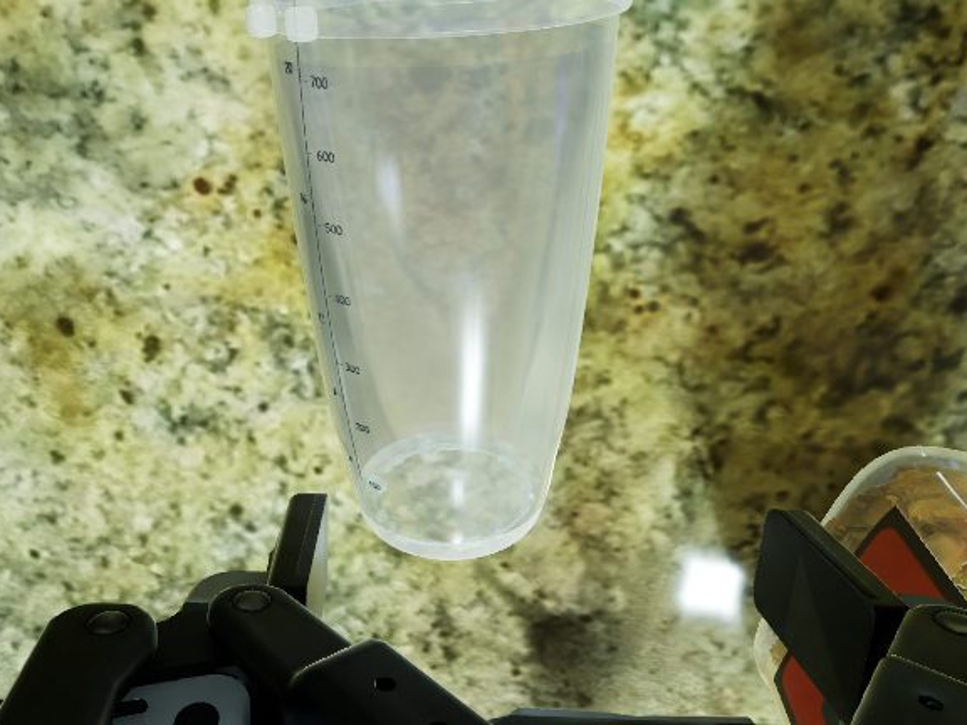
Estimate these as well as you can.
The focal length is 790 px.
Prompt: Next target the clear cup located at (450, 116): what gripper-frame move gets the fingertips there? [centimetres] Reply in plain English.
Response: It's 1.7 cm left, 8.4 cm up and 2.8 cm forward.

Prompt: Next target point (714, 136): what gripper-frame move gets the fingertips there? [centimetres] Reply in plain English.
Response: It's 7.4 cm right, 8.3 cm up and 11.5 cm forward.

Prompt: Left or right of the gripper: point (870, 393)? Reply in plain English.
Response: Right, I think.

Prompt: Looking down the gripper's axis, how far ahead of the tips is point (870, 393)? [centimetres] Reply in plain English.
Response: 12.6 cm in the pointing direction.

